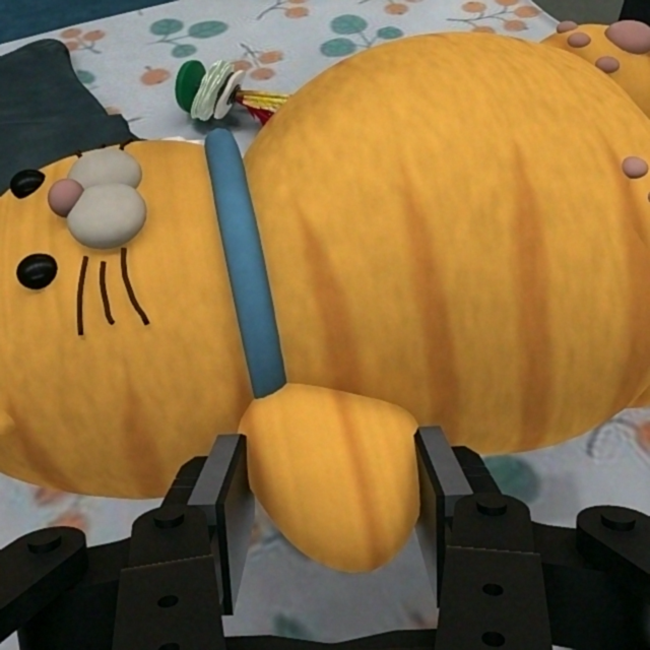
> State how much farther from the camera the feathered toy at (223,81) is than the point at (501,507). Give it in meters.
About 0.379 m further away.
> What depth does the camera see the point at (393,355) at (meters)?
Depth: 0.142 m.
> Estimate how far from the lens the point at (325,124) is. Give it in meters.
0.153 m from the camera.
